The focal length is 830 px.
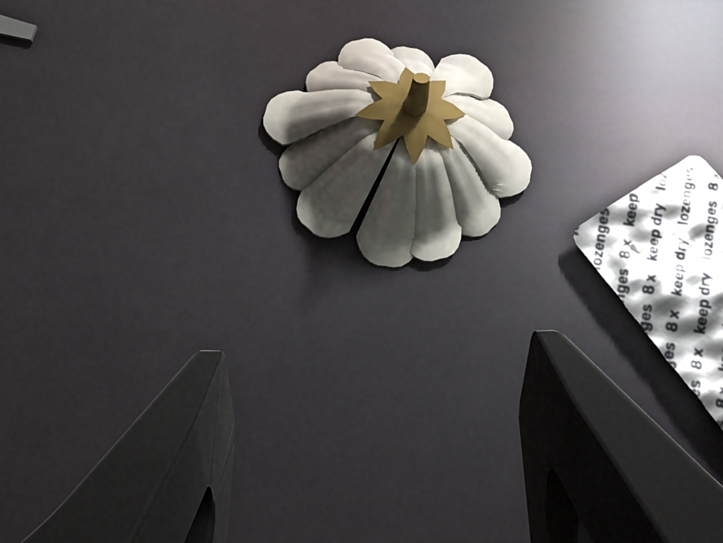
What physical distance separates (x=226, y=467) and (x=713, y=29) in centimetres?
18.5

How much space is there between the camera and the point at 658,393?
184 millimetres

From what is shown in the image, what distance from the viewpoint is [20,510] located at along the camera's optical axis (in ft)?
0.578

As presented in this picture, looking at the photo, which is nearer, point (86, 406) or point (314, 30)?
point (86, 406)

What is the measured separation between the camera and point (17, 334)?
0.622 ft

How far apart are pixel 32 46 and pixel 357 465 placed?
13.6cm

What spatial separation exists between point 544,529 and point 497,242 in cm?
11.7

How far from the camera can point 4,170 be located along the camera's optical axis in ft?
0.669

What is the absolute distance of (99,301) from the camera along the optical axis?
0.630 ft

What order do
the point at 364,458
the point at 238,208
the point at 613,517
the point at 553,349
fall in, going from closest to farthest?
the point at 613,517
the point at 553,349
the point at 364,458
the point at 238,208

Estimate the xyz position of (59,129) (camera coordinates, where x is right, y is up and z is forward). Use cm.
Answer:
(-7.6, 3.5, 20.8)

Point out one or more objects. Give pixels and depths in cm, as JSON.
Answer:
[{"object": "small grey scrap", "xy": [13, 29], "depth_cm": 21.6}, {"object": "white flower ornament", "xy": [455, 163], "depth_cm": 18.4}]

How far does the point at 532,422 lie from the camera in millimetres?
91

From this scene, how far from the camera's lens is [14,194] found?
202 millimetres

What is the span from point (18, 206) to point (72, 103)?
1.19 inches

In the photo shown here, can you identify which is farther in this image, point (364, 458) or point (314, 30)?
point (314, 30)

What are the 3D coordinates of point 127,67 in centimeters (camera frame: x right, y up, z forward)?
(-6.0, 5.3, 21.4)

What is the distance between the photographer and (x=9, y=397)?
7.26 inches
